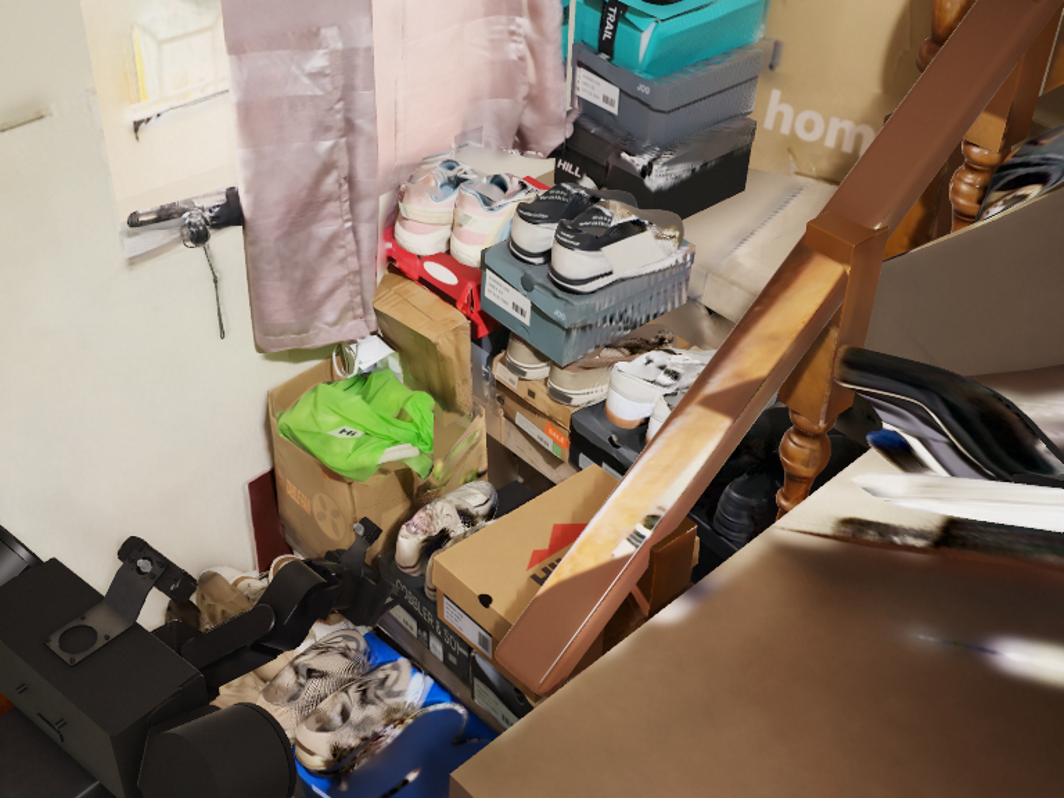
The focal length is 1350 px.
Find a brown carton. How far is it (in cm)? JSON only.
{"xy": [448, 360], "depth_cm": 206.7}
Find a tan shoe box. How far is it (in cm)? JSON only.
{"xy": [550, 431], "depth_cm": 212.4}
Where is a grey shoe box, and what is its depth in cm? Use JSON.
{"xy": [655, 304], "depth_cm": 208.5}
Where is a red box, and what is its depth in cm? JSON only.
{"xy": [467, 294], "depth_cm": 210.1}
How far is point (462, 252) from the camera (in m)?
2.109
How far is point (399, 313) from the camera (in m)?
2.061
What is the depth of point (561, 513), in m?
1.894
